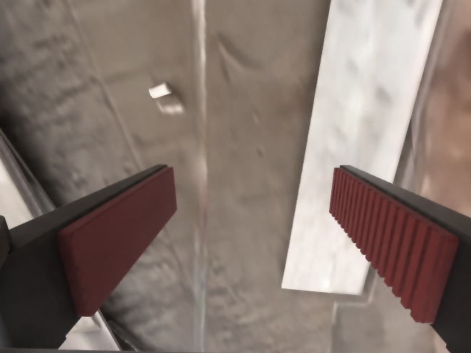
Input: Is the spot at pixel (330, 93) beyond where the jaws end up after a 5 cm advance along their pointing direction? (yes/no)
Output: No.
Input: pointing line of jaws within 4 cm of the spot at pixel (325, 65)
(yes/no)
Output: No.
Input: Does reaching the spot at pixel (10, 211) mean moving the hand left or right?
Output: Left.
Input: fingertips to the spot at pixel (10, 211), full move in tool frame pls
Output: Left: 13.8 cm; down: 1.9 cm; forward: 1.1 cm.
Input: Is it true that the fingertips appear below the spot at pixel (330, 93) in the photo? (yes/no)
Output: Yes.
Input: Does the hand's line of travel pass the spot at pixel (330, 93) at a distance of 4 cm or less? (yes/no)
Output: No.
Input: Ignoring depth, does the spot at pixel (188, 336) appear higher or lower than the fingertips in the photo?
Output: Lower.
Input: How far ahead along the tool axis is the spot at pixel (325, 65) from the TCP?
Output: Roughly 2.5 cm.
